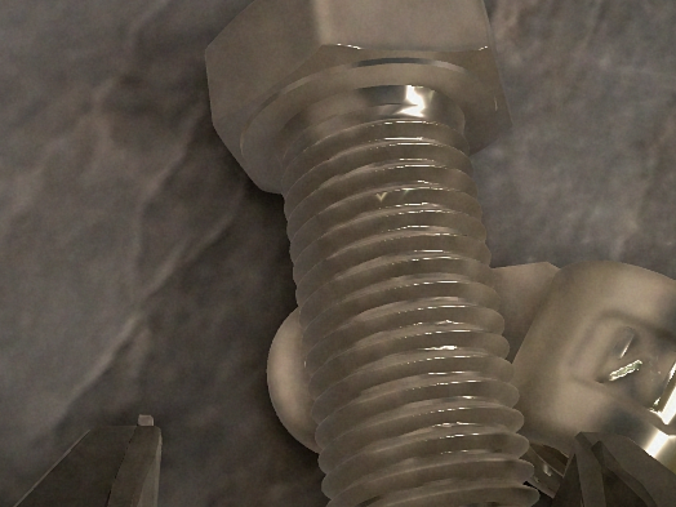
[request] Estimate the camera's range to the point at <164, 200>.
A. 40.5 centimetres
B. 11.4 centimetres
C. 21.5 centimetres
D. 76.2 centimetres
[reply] B. 11.4 centimetres
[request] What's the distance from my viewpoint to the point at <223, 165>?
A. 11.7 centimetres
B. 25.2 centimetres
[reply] A. 11.7 centimetres
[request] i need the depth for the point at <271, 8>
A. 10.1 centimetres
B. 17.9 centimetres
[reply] A. 10.1 centimetres
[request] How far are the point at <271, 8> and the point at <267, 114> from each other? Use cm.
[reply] 0.8 centimetres.
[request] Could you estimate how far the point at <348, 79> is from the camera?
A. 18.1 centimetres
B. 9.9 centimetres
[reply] B. 9.9 centimetres
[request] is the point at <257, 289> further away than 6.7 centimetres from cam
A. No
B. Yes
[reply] B. Yes
